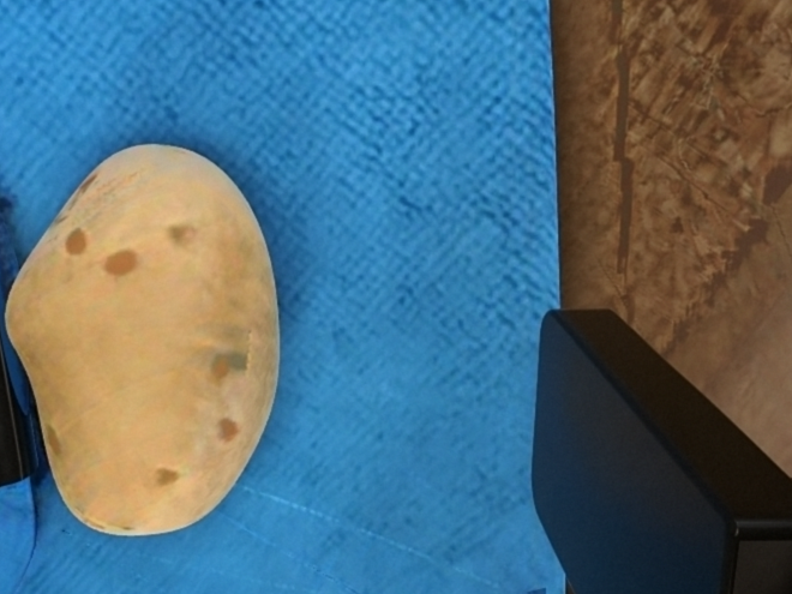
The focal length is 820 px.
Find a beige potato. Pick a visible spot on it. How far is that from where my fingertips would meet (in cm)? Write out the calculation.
Where the fingertips would meet: pixel (204, 364), depth ~ 8.8 cm
Beige potato: pixel (174, 407), depth ~ 11.1 cm
Forward = object depth - fingertip depth = 11.1 - 8.8 = 2.3 cm
Right of the fingertips ~ -0.7 cm
Down from the fingertips ~ 1.0 cm
Distance = sqrt(forward**2 + right**2 + down**2) = sqrt(2.3**2 + (-0.7)**2 + 1.0**2) = 2.6 cm
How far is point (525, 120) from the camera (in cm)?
13.1
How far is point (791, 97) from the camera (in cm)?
14.5
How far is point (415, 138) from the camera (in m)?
0.14
